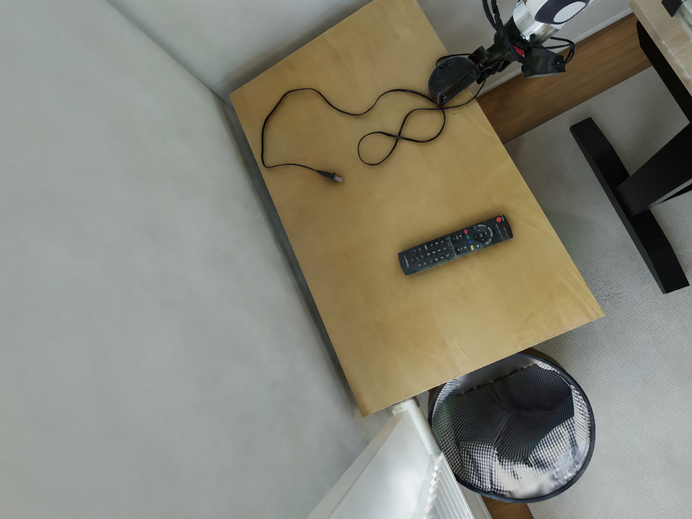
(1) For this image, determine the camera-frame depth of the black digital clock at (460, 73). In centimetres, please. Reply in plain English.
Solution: The depth of the black digital clock at (460, 73) is 80.0 cm.
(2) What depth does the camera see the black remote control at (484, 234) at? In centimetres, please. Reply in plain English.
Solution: The black remote control at (484, 234) sits 76.3 cm from the camera.
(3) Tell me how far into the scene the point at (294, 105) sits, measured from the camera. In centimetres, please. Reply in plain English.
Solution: The distance between the lens and the point at (294, 105) is 94.9 cm.
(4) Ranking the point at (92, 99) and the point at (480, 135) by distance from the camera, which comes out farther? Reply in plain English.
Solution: When the point at (92, 99) and the point at (480, 135) are compared by camera distance, the farther is the point at (480, 135).
